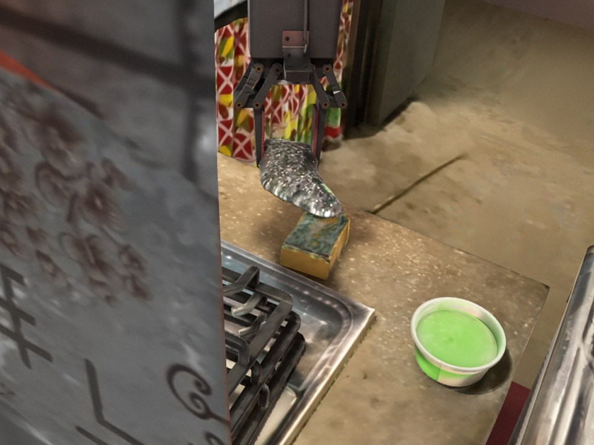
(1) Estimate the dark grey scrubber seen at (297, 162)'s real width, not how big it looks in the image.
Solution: 60 mm
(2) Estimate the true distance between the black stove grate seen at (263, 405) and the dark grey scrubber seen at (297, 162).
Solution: 276 mm
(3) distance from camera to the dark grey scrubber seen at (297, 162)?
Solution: 772 mm
